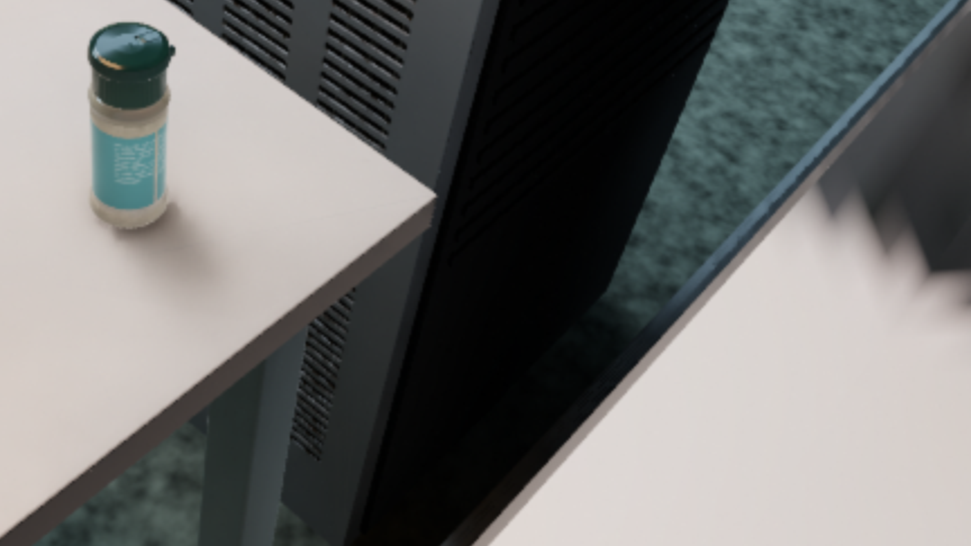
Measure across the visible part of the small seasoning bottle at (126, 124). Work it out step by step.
Physical size ≈ 3.5 cm
Edges: (89, 124), (168, 124)
Apparent size = 168 - 89 = 79 px
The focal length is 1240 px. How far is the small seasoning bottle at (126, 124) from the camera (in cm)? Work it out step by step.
Depth = focal length * physical size / apparent size = 1240 * 3.5 / 79 = 54.9 cm
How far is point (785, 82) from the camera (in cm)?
203.4
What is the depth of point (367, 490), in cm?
125.9
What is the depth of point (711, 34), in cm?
129.6
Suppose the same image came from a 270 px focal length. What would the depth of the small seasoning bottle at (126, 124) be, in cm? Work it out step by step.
Depth = focal length * physical size / apparent size = 270 * 3.5 / 79 = 12.0 cm
